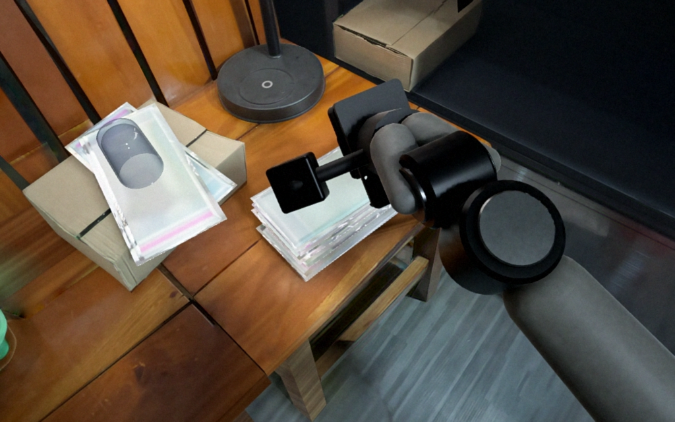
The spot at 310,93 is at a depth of 72.2 cm.
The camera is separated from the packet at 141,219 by 52.1 cm.
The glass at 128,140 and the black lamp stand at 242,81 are 28.7 cm apart.
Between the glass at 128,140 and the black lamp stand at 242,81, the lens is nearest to the glass.
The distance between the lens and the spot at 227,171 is 60.0 cm.
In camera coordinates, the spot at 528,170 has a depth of 72.5 cm.
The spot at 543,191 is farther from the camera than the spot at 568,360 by 44.5 cm.
